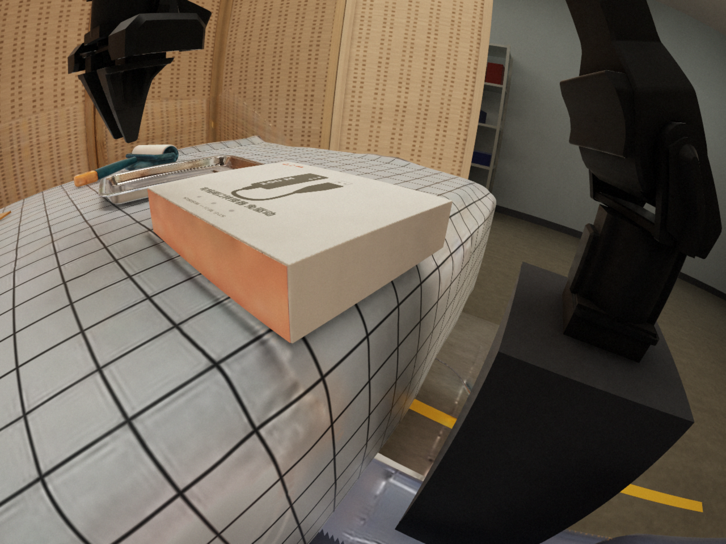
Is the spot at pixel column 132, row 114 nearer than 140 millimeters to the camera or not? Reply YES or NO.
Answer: NO
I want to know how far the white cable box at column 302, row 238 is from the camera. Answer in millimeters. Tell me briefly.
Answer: 144 millimeters, roughly.
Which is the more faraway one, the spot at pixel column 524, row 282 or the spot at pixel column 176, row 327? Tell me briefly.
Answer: Looks like the spot at pixel column 524, row 282.
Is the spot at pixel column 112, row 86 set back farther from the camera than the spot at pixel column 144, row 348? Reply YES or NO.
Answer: YES
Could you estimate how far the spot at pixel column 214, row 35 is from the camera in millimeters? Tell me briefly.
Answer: Maybe 857 millimeters.
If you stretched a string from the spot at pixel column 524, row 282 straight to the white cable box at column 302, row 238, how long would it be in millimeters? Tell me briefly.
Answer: Close to 173 millimeters.
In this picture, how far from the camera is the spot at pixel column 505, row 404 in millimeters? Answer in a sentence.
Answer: It's roughly 158 millimeters from the lens.
